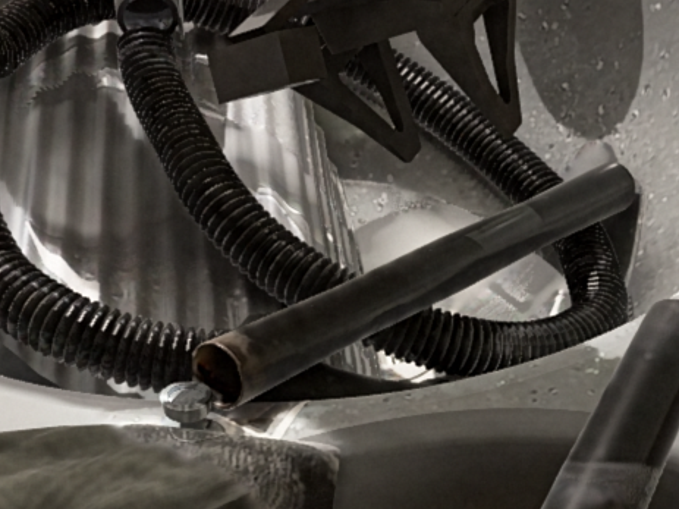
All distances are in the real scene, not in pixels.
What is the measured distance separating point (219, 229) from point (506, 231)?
0.174 m

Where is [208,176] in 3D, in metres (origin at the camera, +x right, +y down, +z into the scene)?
(-0.078, -0.046, 0.889)

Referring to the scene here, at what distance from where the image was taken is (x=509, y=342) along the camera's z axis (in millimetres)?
873

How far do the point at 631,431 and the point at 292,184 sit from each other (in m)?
0.467

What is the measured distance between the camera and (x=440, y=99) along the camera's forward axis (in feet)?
3.579

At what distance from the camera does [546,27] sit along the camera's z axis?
109.0 cm

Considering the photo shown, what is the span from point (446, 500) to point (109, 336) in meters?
0.193

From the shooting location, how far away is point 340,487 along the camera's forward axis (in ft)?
2.316

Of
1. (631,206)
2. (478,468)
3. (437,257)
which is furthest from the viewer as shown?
(631,206)

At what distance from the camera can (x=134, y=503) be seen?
662 millimetres

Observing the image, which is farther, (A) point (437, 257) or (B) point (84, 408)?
(A) point (437, 257)

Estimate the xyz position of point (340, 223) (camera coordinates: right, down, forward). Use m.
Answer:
(0.001, -0.022, 1.084)

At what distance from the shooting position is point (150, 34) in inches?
38.23

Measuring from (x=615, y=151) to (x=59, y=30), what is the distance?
398 mm

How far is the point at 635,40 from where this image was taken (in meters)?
1.037

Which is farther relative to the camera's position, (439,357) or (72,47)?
(72,47)

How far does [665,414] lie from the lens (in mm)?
574
